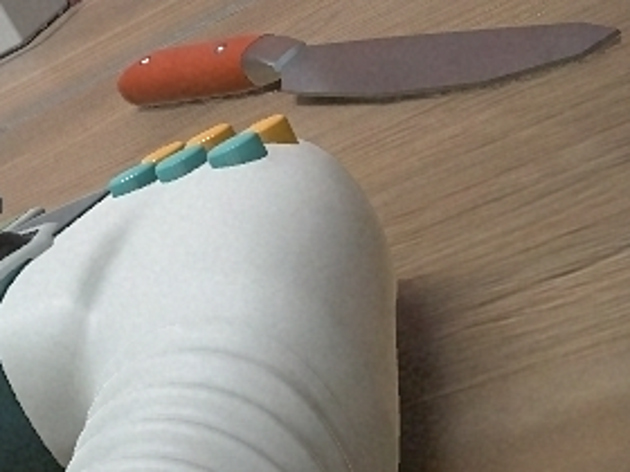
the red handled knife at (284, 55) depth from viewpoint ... 36.2 centimetres
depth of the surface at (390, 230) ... 23.8 centimetres
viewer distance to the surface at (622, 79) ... 24.6 centimetres
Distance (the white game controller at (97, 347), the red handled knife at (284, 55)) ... 21.9 centimetres
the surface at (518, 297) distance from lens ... 19.2 centimetres
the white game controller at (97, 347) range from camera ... 15.3 centimetres
